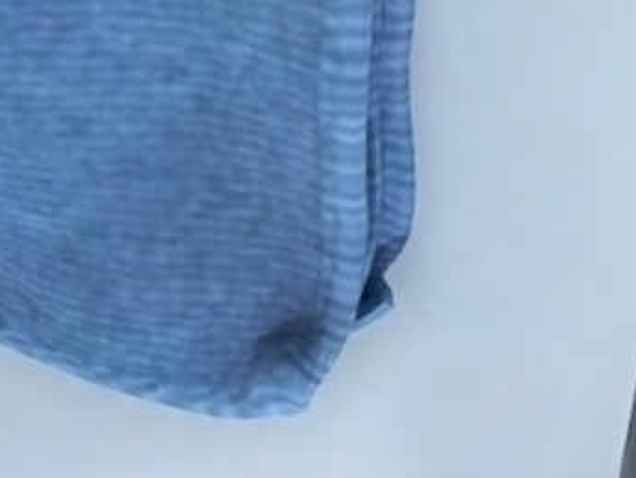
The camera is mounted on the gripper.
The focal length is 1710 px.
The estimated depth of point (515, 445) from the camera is 256 mm.
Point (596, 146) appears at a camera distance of 211 mm.
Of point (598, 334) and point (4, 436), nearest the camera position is point (598, 334).
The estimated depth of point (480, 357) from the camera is 245 mm.
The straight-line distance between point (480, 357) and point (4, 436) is 101 mm.
